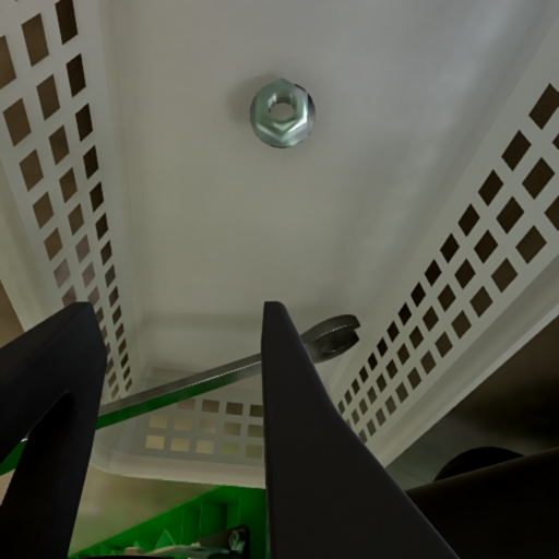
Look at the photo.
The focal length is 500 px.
depth of the nut at (259,111)
In centimetres, please.
Around 12.2 cm
What is the true 3D distance from the nut at (259,111) to the spot at pixel (354,8), in centimetres?
Around 3.1 cm
If I'm looking through this camera, how far away is the open end wrench at (179,393), in centimetres?
Around 18.7 cm
dist the spot at pixel (306,174) to the open end wrench at (179,393), in centimetres?
Around 9.5 cm
Please tell me the depth of the spot at pixel (379,63) as seen from the camera. In centimetres, please.
Around 12.2 cm
Judging from the image, how far is the spot at pixel (379,63) from the spot at pixel (296,268), in centimetres?
Around 8.3 cm
